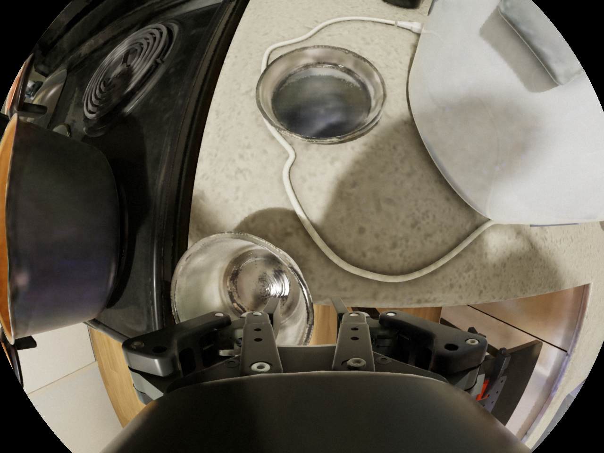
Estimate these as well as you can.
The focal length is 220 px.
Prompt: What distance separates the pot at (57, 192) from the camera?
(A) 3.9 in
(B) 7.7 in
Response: (A)

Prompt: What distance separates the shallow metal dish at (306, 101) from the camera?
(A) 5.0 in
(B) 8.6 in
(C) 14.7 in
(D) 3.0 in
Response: (B)

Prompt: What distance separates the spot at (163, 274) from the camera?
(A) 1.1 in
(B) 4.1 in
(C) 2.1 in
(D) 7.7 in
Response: (D)

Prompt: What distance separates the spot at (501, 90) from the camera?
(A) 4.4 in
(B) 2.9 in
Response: (B)

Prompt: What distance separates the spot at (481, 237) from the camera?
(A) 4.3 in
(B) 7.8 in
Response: (B)

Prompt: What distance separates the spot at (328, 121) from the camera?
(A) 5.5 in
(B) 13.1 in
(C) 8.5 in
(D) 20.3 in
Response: (C)

